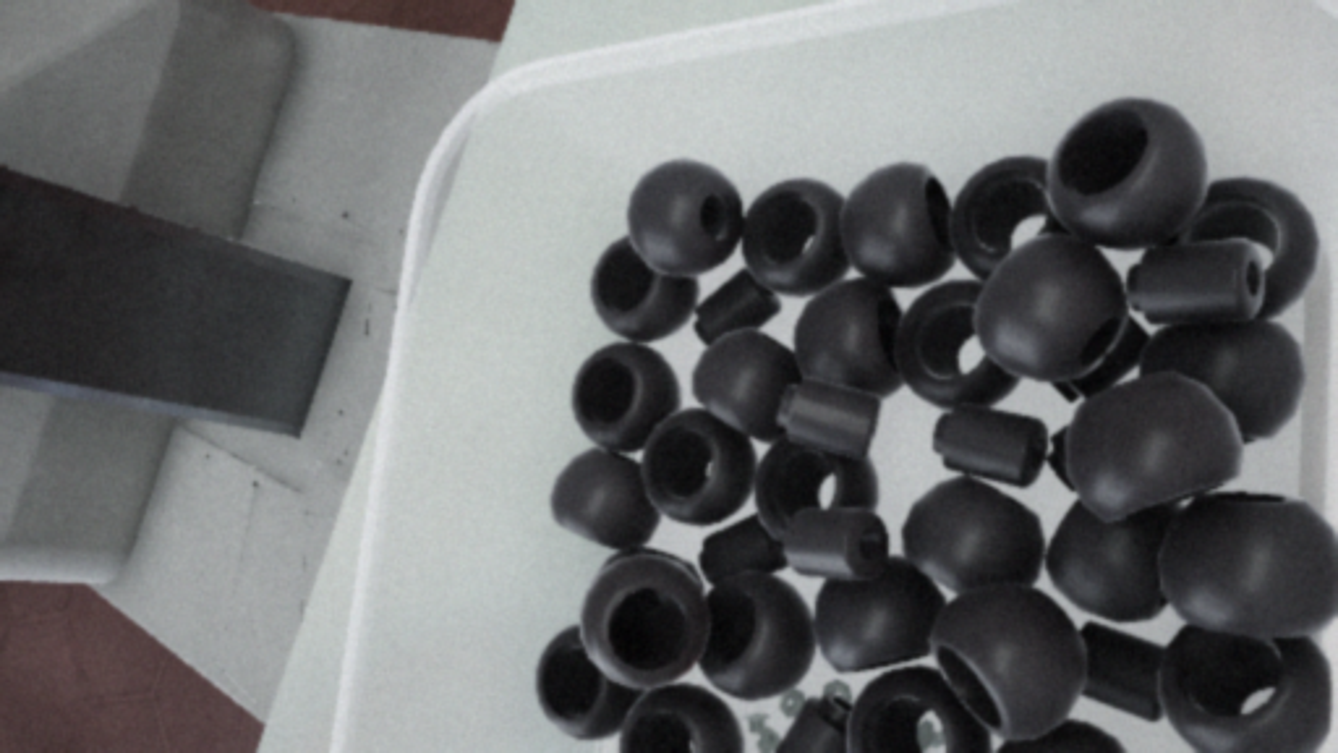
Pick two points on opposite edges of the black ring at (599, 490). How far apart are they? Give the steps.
Actual size ≈ 1.7 cm
Edges: (558, 473), (658, 523)
Size in pixels = √((658 - 558)² + (523 - 473)²) = 112 px
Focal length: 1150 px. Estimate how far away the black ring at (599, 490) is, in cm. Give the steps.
Distance from the camera = focal length × actual size / size in pixels = 1150 × 1.7 / 112 = 17.5 cm
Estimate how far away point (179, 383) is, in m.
0.752
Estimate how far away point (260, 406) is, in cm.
80.4
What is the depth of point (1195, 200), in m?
0.129
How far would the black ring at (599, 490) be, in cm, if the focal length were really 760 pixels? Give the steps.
Distance from the camera = focal length × actual size / size in pixels = 760 × 1.7 / 112 = 11.5 cm
